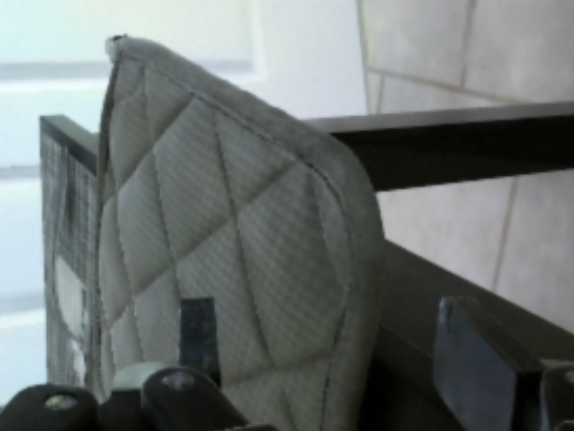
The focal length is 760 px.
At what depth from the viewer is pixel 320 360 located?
226mm

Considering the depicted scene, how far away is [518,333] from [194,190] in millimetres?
125

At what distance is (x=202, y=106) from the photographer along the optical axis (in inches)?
10.98

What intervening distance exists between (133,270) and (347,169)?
6.02 inches

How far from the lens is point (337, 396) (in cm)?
21.9

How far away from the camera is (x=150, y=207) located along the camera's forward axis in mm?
315

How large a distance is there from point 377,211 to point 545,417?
0.095 m

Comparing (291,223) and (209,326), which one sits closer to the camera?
(209,326)

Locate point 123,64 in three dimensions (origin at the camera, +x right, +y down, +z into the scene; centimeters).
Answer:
(-7.6, -7.0, 34.4)

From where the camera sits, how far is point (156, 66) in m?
0.310

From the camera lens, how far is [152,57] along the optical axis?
1.024 ft

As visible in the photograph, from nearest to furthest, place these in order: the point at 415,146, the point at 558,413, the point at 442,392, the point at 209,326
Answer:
the point at 558,413, the point at 209,326, the point at 442,392, the point at 415,146

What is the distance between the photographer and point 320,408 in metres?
0.228

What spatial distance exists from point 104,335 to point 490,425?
285 mm

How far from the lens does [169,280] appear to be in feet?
0.992

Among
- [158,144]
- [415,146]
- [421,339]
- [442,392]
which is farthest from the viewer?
[415,146]

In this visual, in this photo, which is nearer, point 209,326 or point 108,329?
point 209,326

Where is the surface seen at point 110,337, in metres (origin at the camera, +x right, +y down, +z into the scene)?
(-0.092, 0.064, 0.386)

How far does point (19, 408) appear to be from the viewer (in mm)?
108

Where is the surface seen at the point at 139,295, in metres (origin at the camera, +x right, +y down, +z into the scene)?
(-0.066, 0.036, 0.334)

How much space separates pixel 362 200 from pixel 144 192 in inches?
5.47

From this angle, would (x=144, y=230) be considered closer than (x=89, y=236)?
Yes

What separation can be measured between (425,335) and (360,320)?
6.5 cm
